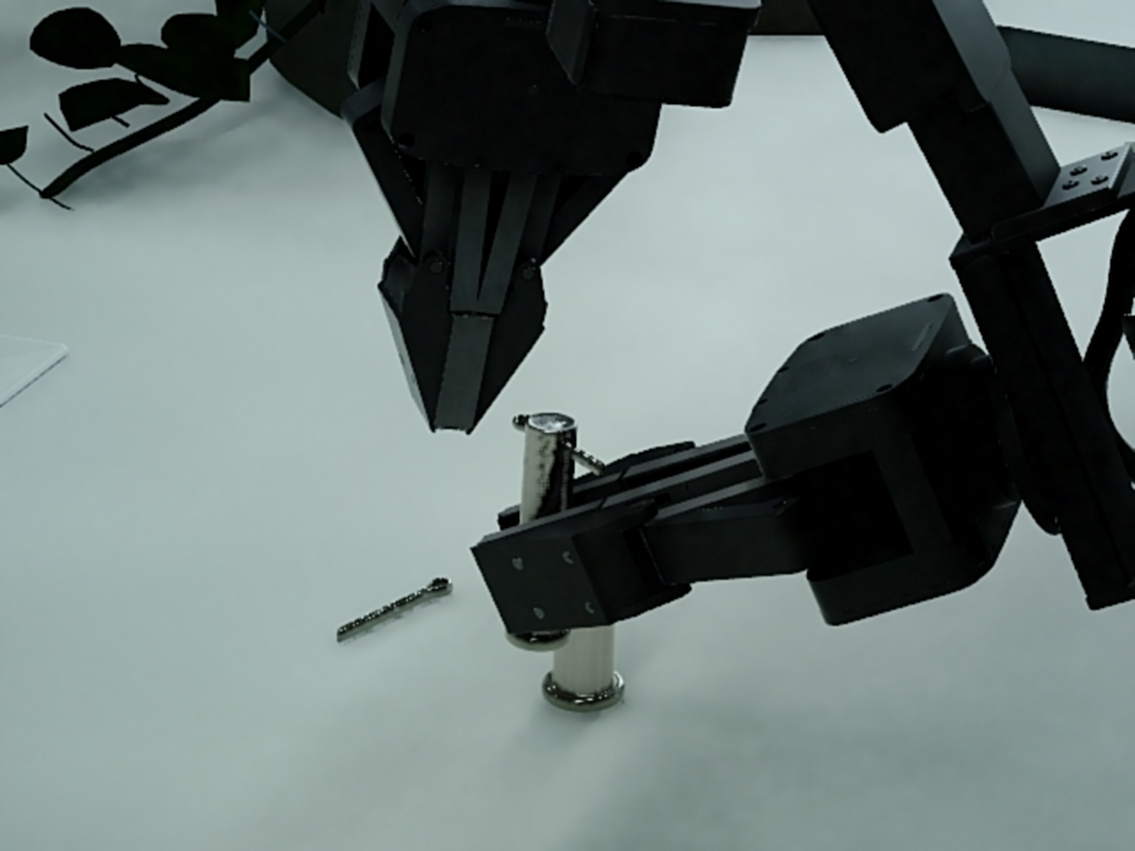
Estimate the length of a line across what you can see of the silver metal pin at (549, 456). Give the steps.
True span ≈ 2.7 cm
Opposite edges: (545, 515), (552, 413)
Span in the image = √((552 - 545)² + (515 - 413)²) = 102 px
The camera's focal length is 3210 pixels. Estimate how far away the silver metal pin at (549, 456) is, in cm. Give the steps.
Distance = focal length · true span / span in the image = 3210 · 2.7 / 102 = 85.0 cm
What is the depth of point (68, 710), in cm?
100.9
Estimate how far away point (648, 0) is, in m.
0.790
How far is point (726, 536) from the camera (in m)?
0.798
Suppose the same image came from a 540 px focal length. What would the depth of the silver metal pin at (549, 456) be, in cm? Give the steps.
Distance = focal length · true span / span in the image = 540 · 2.7 / 102 = 14.3 cm
